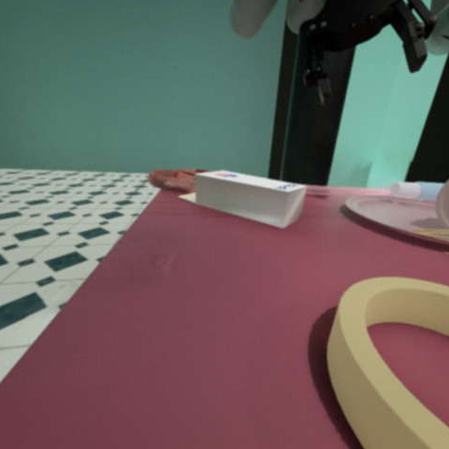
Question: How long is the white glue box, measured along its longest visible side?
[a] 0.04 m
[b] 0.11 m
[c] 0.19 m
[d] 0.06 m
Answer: b

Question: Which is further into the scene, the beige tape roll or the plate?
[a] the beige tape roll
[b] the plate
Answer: b

